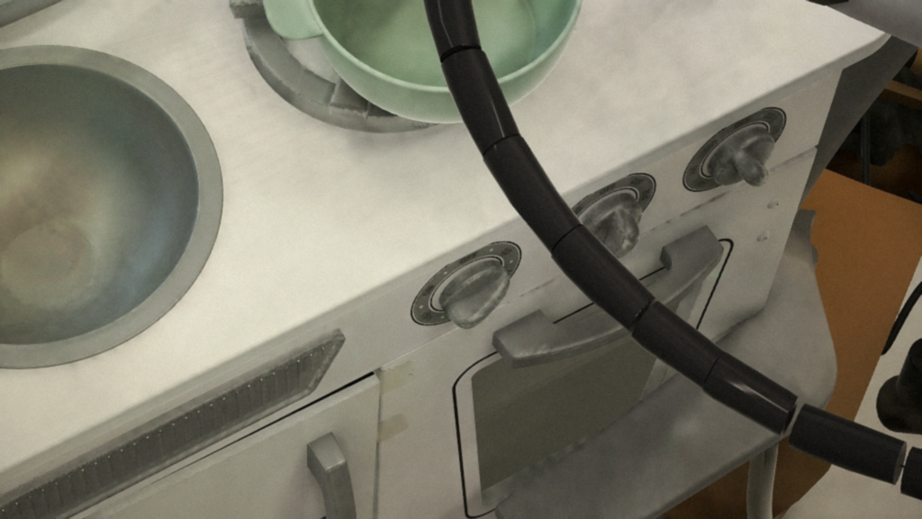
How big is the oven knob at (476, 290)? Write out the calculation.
Actual size ≈ 3.4 cm
Opposite edges: (449, 318), (502, 265)
Apparent size = √((502 − 449)² + (318 − 265)²) = 75 px
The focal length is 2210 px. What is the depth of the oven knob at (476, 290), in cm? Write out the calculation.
Depth = focal length × actual size / apparent size = 2210 × 3.4 / 75 = 100.2 cm
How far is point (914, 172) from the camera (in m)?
1.801
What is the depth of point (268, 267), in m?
0.957
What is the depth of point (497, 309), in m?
1.055
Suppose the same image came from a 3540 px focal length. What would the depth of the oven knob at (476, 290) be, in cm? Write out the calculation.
Depth = focal length × actual size / apparent size = 3540 × 3.4 / 75 = 160.5 cm
